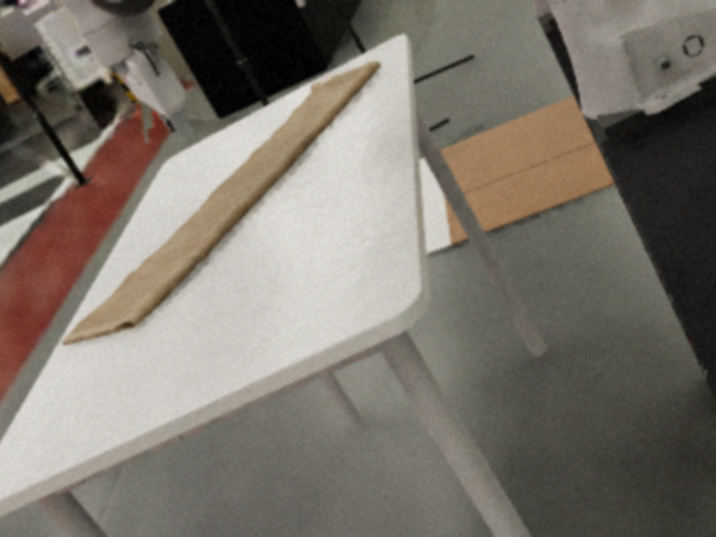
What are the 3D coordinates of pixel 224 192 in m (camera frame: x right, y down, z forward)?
(-0.229, -0.130, 1.672)

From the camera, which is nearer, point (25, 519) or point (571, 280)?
point (571, 280)

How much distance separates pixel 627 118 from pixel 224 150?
1077mm

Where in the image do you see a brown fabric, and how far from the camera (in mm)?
(176, 265), 1465 mm

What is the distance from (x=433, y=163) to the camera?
2.08m

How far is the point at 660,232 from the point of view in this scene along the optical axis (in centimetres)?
114.3

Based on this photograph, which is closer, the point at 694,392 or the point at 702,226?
the point at 702,226

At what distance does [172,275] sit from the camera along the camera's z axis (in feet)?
4.65

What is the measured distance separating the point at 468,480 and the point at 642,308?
1.24m

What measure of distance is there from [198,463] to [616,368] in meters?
1.14

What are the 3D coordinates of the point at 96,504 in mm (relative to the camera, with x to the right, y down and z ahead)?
(-724, 652, 2680)

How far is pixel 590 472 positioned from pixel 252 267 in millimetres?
900

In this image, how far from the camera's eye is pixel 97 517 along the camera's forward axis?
102.95 inches

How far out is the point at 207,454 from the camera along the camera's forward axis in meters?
2.63

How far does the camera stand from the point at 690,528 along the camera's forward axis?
65.26 inches

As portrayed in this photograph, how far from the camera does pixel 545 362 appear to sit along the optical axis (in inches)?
88.90

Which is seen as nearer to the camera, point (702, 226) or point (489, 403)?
point (702, 226)

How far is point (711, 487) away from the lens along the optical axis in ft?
5.62
